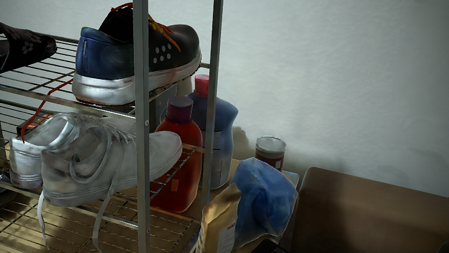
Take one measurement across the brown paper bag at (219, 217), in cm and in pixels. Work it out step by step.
Real size: about 6.9 cm
Edges: (202, 215), (236, 220)
Size in the image = sqrt((236 - 202)^2 + (220 - 215)^2) = 34 px
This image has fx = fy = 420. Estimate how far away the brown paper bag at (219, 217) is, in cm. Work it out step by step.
Distance = focal length * real size / size in the image = 420 * 6.9 / 34 = 85.2 cm
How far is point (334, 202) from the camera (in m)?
1.066
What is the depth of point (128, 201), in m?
1.065
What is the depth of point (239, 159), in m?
1.350
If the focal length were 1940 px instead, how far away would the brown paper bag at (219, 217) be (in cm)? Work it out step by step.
Distance = focal length * real size / size in the image = 1940 * 6.9 / 34 = 393.7 cm
